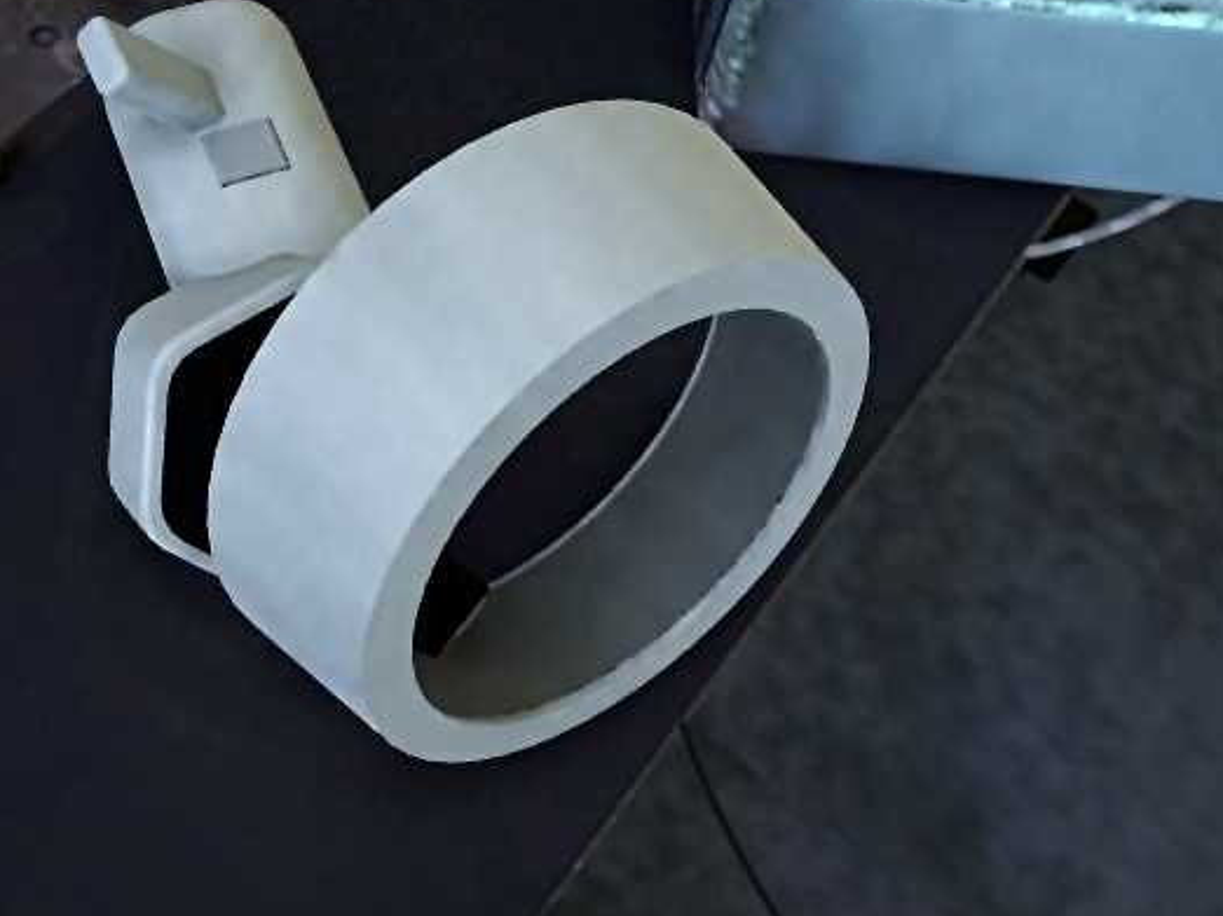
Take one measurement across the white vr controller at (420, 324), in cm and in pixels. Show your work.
Actual size ≈ 12.5 cm
Edge pixels: (79, 33), (740, 598)
Size in pixels = √((740 − 79)² + (598 − 33)²) = 870 px
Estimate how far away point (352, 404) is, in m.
0.16
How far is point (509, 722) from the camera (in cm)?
19.8
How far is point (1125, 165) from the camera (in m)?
0.27
